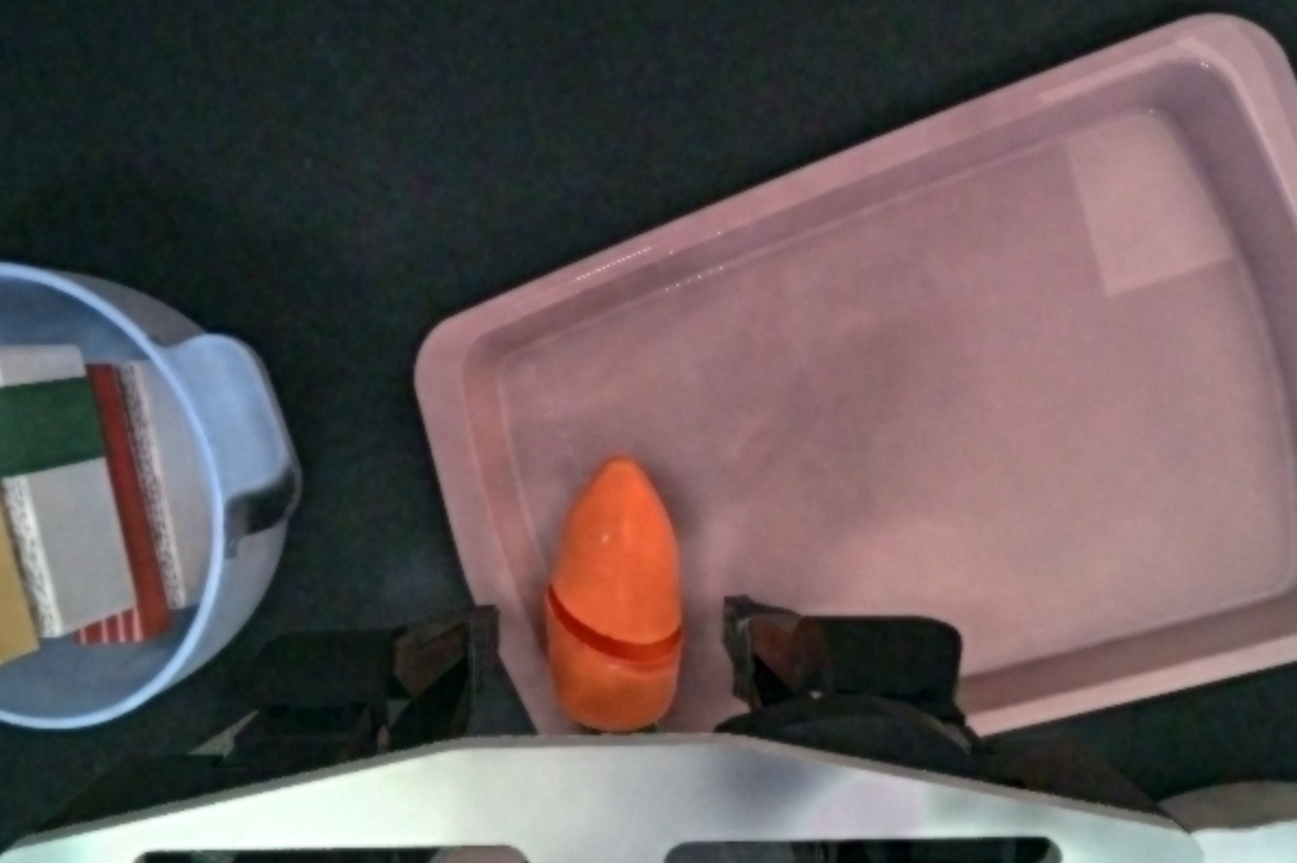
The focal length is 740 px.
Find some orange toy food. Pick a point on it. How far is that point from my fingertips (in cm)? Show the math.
Where the fingertips would meet: pixel (610, 621), depth ≈ 20.8 cm
Orange toy food: pixel (601, 671), depth ≈ 17.9 cm
Ahead = object depth - fingertip depth = 17.9 - 20.8 = -2.9 cm
Right of the fingertips ≈ -0.2 cm
Down from the fingertips ≈ 0.6 cm
Total distance = √(ahead² + right² + down²) = √((-2.9)² + (-0.2)² + 0.6²) = 3.0 cm
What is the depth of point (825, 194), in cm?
17.8
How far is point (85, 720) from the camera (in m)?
0.190
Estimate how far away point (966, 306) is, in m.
0.186
